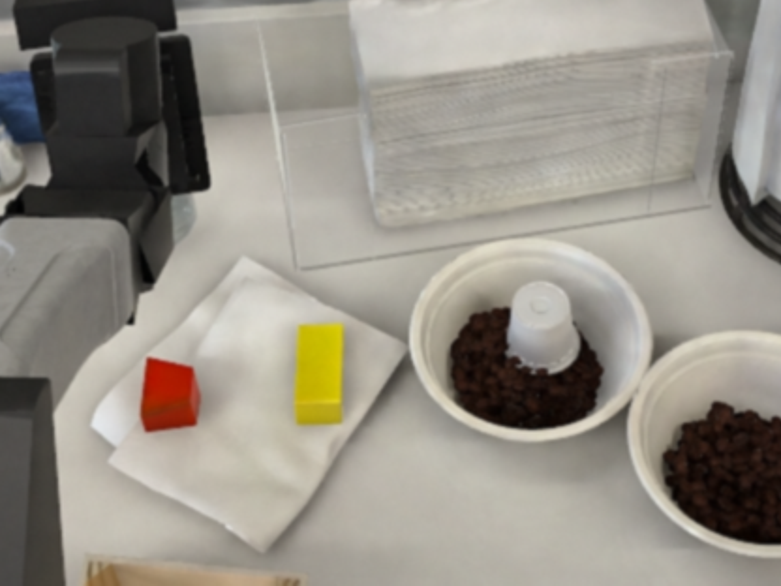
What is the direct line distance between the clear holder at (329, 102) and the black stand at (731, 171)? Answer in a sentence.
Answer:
The straight-line distance between the clear holder at (329, 102) and the black stand at (731, 171) is 29.6 cm.
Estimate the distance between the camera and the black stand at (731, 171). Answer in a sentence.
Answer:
The black stand at (731, 171) sits 111.4 cm from the camera.
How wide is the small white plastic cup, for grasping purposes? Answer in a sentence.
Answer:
The breadth of the small white plastic cup is about 4.4 cm.
